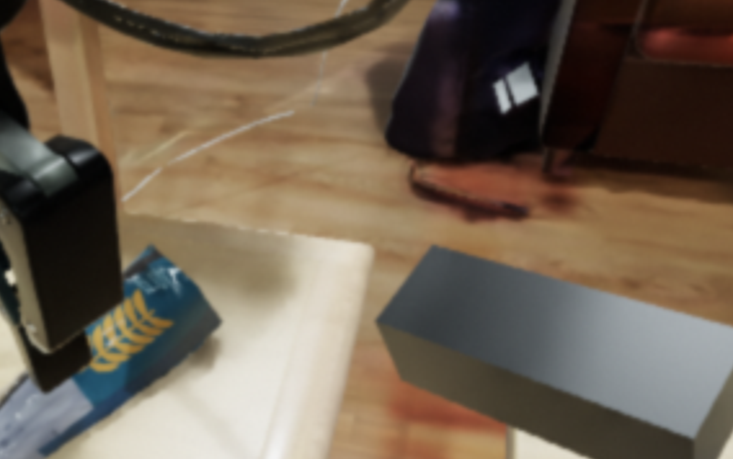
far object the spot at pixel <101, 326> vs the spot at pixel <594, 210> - the spot at pixel <594, 210>
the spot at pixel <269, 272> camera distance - 40.1 cm
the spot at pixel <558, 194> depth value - 167.1 cm
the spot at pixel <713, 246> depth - 158.5 cm
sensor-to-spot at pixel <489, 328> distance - 4.1 cm
